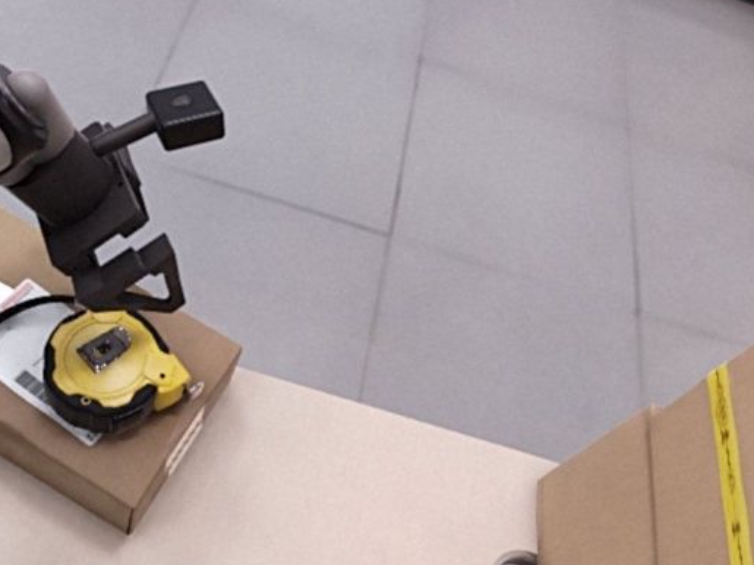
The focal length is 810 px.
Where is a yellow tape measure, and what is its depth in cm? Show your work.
Pixel: (106, 373)
Edges: (60, 418), (158, 333)
Span in the image = √((158 - 60)² + (418 - 333)²) = 130 px
True span ≈ 8.9 cm
Distance = focal length · true span / span in the image = 810 · 8.9 / 130 = 55.5 cm
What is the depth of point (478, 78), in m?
2.155
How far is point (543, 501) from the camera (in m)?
0.701
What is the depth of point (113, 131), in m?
0.516
